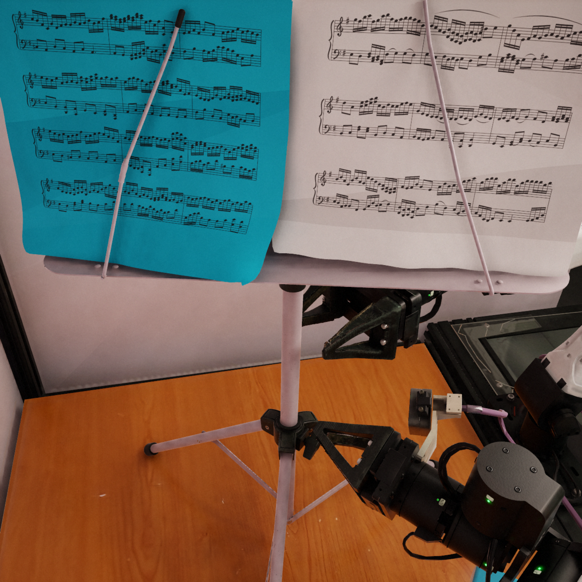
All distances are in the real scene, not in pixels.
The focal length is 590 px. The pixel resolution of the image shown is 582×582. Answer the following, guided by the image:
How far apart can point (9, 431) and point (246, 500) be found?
0.398 metres

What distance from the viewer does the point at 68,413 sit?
95.7cm

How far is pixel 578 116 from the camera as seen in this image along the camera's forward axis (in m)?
0.380

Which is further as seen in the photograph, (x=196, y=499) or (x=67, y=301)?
(x=67, y=301)

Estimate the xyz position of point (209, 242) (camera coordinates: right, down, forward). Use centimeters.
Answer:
(-5.9, -3.5, 43.2)

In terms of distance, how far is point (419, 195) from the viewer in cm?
41.5

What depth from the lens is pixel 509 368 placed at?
41.78 inches

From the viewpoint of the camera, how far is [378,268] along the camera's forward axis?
442 mm

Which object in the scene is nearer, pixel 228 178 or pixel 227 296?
pixel 228 178

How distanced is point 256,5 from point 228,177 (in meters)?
0.112

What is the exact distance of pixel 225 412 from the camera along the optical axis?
964mm

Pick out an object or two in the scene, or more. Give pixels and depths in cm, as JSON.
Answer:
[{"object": "white music stand", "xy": [303, 272], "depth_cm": 44.1}]

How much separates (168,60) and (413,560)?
676 mm

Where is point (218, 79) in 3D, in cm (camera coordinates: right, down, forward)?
(-4.8, -14.0, 39.5)

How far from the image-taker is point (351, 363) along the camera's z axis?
41.66 inches

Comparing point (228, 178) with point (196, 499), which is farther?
point (196, 499)

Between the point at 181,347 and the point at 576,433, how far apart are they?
2.113 feet

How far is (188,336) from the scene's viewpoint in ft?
3.435
